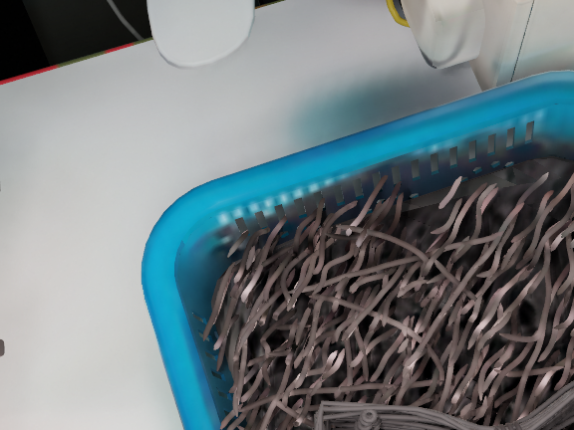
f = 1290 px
What's the depth of the surface at 283,423 in this frame?
A) 0.215 metres
B) 1.039 metres
C) 0.473 metres
D) 2.282 metres
C) 0.473 metres

What is the true 3D distance from the surface at 68,292 to the surface at 519,397?
A) 0.208 metres
B) 0.411 metres
A) 0.208 metres

i need the depth for the surface at 291,266
A) 0.497 metres
B) 1.719 metres
C) 0.924 metres
D) 0.267 metres
A) 0.497 metres

Which is farther from the spot the photo was taken from, the surface at 143,317 or the surface at 519,397?
A) the surface at 143,317
B) the surface at 519,397
A) the surface at 143,317

I'd like to know which is nearer the camera: the surface at 68,292 or the surface at 469,416.
A) the surface at 469,416
B) the surface at 68,292
A) the surface at 469,416

Let me know whether the surface at 65,319 is farther from the camera than 0.3 metres.
A) No
B) Yes
B) Yes

I want to know how far the surface at 283,423 is from the surface at 65,319.
A) 0.133 metres
B) 0.065 metres
C) 0.275 metres
D) 0.565 metres
A) 0.133 metres

